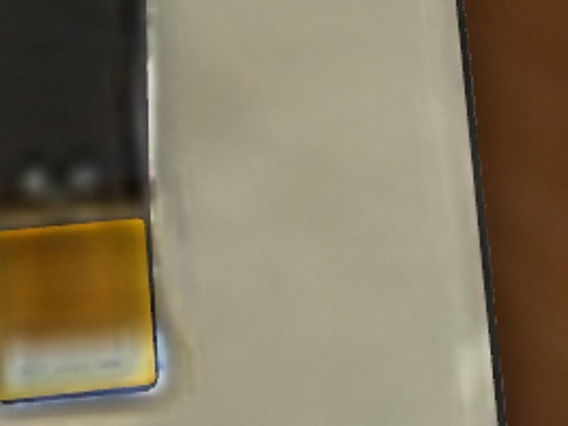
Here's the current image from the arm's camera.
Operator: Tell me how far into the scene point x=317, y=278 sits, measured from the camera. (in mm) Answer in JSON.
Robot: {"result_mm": 122}
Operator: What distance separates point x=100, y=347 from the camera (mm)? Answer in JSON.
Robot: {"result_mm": 118}
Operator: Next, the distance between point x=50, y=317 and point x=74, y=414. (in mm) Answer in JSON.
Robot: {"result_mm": 8}
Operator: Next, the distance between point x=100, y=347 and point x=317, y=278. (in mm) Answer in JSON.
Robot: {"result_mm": 18}
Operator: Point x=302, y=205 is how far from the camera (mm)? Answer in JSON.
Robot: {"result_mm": 123}
